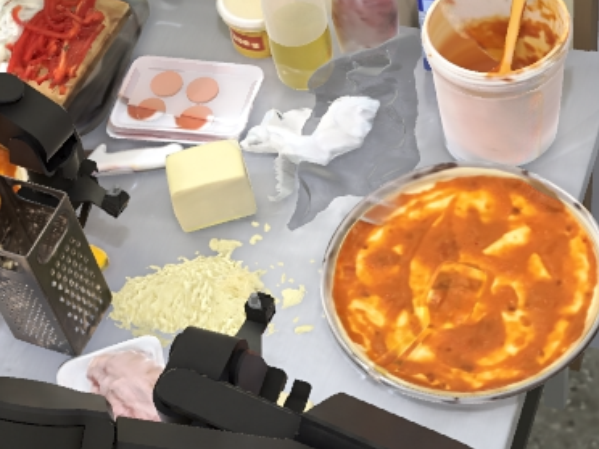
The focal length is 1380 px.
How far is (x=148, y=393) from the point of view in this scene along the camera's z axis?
1.587 metres

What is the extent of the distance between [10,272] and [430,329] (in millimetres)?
492

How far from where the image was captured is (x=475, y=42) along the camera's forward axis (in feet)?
5.863

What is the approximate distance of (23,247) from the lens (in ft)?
5.524

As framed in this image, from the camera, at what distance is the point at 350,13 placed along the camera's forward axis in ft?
5.985

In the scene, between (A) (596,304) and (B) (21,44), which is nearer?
(A) (596,304)

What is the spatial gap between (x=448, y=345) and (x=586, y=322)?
0.161 meters

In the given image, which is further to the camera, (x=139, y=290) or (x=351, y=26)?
(x=351, y=26)

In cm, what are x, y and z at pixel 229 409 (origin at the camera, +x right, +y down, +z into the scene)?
(-6.5, 17.1, 126.7)

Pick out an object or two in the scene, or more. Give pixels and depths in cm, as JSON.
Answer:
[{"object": "metal box grater", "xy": [0, 258], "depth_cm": 164.3}, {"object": "pepperoni tray", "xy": [147, 102], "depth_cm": 190.2}]

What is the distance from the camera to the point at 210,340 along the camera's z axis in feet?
4.376

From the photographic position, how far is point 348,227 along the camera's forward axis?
1715mm

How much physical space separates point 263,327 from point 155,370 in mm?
222

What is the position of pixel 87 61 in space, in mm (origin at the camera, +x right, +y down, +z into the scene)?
(-275, -211, 1789)

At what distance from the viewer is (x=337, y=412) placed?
1232mm

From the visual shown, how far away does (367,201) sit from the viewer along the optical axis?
172.8cm

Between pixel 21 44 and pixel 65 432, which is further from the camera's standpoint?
pixel 21 44

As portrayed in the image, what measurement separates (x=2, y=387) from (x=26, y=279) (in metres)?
0.424
